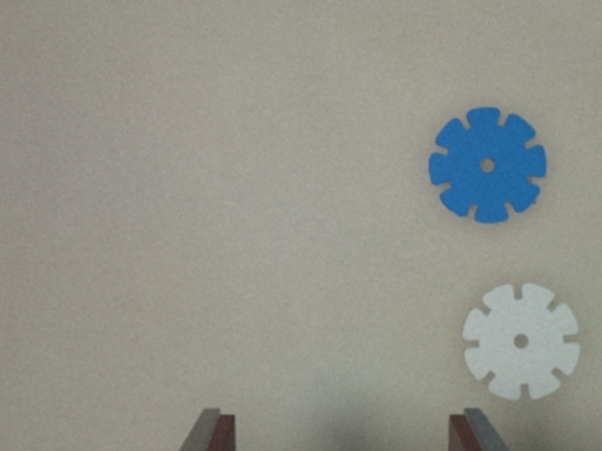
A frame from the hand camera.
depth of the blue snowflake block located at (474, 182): 23.5 cm
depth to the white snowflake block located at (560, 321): 23.1 cm
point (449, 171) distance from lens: 23.5 cm
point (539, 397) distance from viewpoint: 23.1 cm
